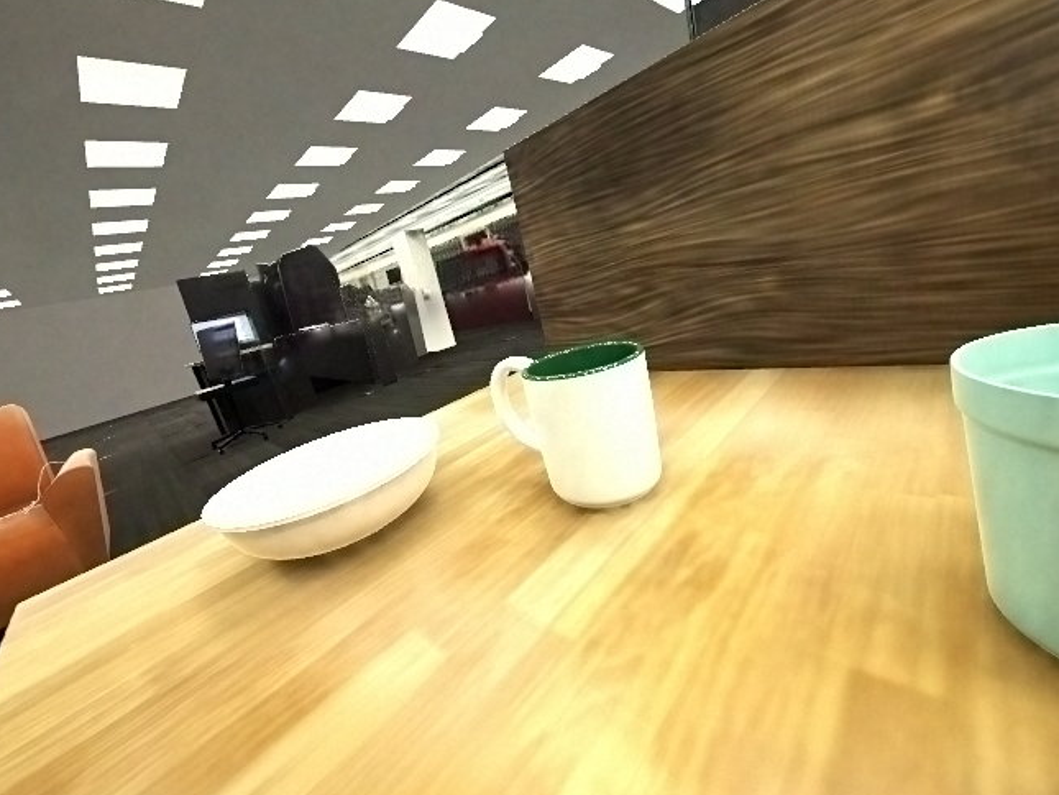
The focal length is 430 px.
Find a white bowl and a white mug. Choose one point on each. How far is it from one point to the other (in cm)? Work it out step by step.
White bowl: at (343, 501), depth ≈ 23.3 cm
White mug: at (614, 404), depth ≈ 22.6 cm
Offset in the image plane ≈ 15.6 cm
Depth offset = 23.3 - 22.6 = 0.7 cm
Total distance = √(offset in the image plane² + depth offset²) = √(15.6² + 0.7²) = 15.6 cm
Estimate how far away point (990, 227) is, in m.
0.281
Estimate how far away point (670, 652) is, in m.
0.151
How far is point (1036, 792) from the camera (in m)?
0.097
